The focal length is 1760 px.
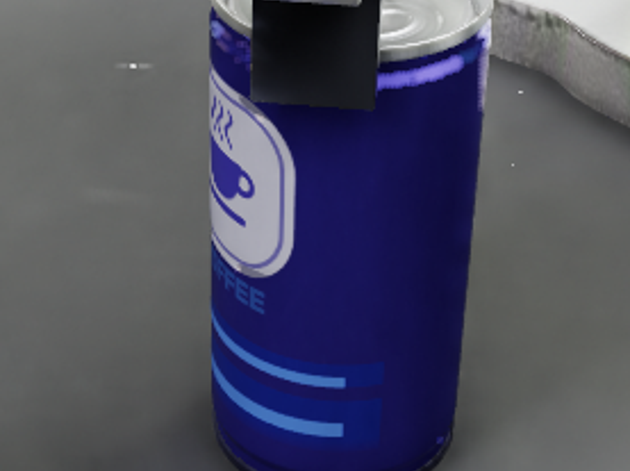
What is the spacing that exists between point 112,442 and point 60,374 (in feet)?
0.085

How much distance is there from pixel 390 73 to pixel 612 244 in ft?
0.494

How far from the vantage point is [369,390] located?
34.2 centimetres

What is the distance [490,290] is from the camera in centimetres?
42.0

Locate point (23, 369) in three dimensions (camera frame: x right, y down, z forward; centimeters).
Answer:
(-6.4, 3.0, 39.1)

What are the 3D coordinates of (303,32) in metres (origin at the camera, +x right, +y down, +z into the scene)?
(-0.002, -0.033, 0.290)

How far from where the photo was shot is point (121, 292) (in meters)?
0.415

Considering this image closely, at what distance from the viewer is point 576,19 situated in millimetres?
492

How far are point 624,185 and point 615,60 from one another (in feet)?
0.128

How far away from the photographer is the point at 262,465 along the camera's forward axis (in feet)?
1.179

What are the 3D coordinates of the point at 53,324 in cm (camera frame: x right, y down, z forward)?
(-6.0, 2.0, 40.5)

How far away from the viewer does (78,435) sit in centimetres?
37.3

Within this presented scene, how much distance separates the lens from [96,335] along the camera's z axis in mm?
402

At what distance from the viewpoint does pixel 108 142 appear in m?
0.470

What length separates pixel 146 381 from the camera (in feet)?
1.275
